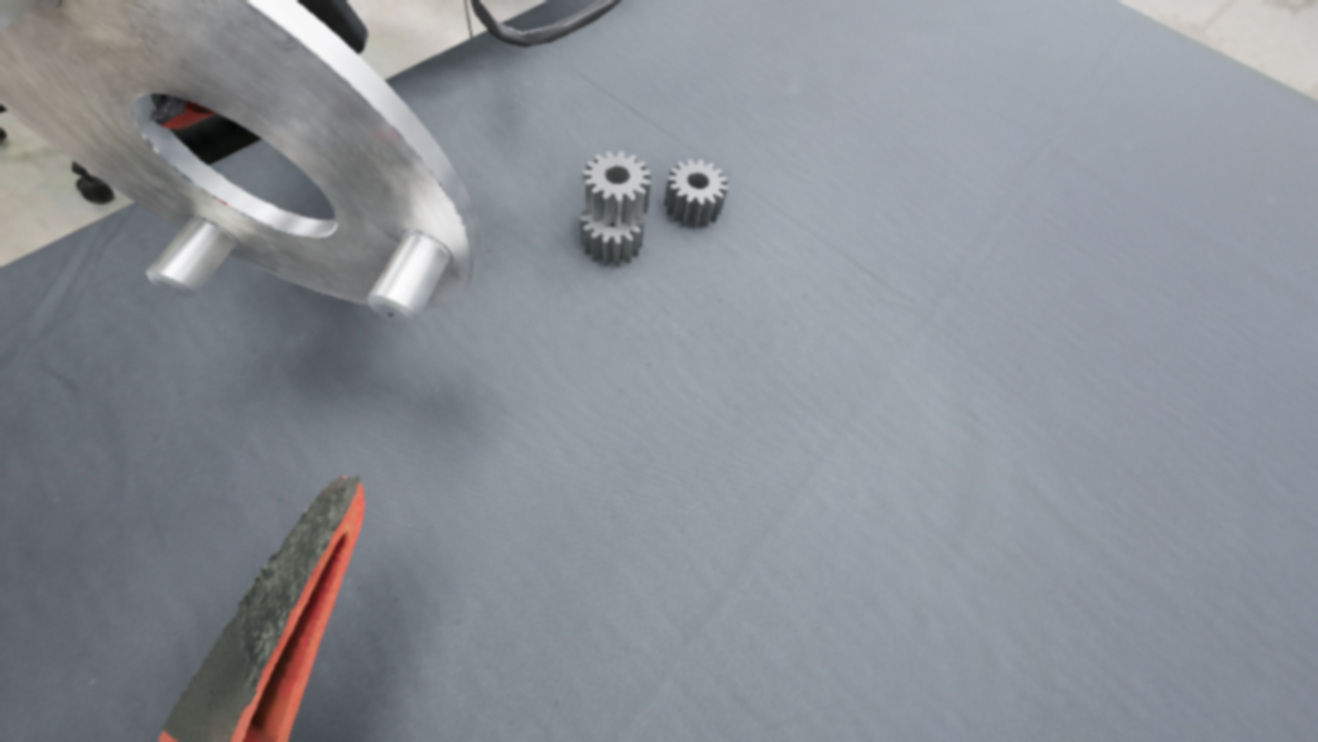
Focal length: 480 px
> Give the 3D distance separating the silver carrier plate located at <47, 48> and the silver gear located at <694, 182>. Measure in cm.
29.3
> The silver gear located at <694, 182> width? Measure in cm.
4.2
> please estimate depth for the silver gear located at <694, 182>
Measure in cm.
34.6
